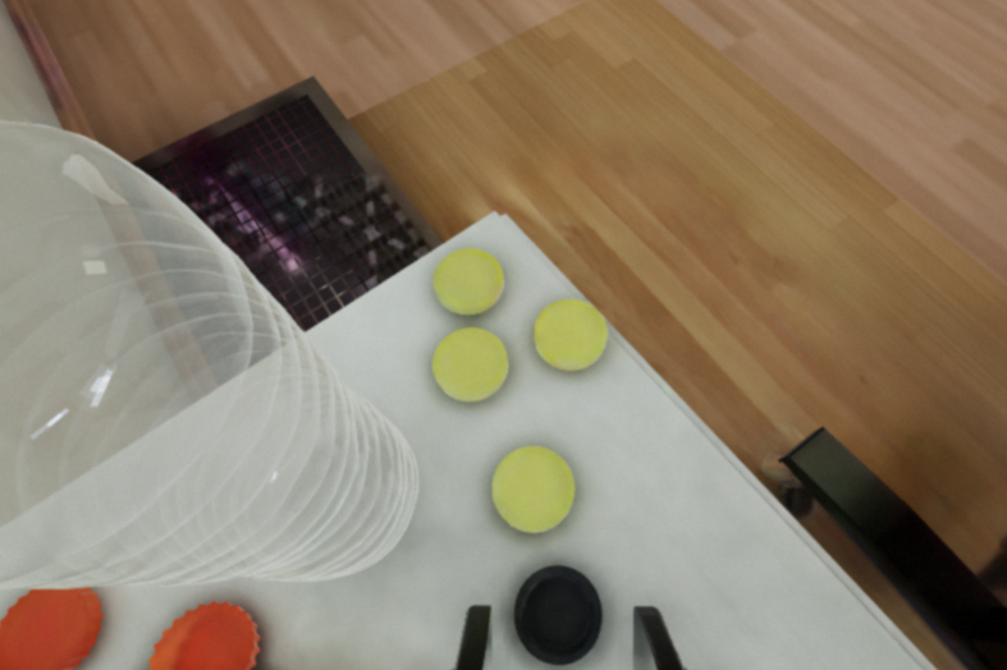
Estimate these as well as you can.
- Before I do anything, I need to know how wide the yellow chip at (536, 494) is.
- 3.2 cm
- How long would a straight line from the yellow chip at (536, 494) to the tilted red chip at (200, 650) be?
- 12.6 cm
